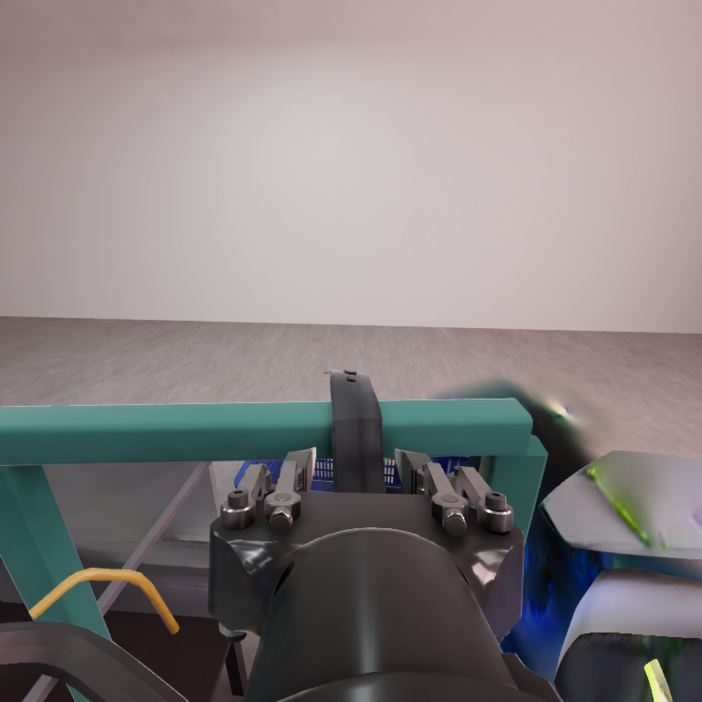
Query: What's the camera depth reading for the long black strip at (347, 468) in centimeters?
Result: 22.2 cm
Query: Which one is closer up, the spot at (154, 560) or the spot at (579, 680)?
Result: the spot at (579, 680)
Query: Does the gap between the lens and the spot at (291, 625) exceed 9.2 cm? Reply YES or NO.
Result: NO
Query: How far does the spot at (640, 463) lie from the point of view of this shot in centimeters?
Result: 105.6 cm
Query: Which of the spot at (186, 591) or the spot at (111, 477) is the shorter distance from the camera?
Result: the spot at (111, 477)
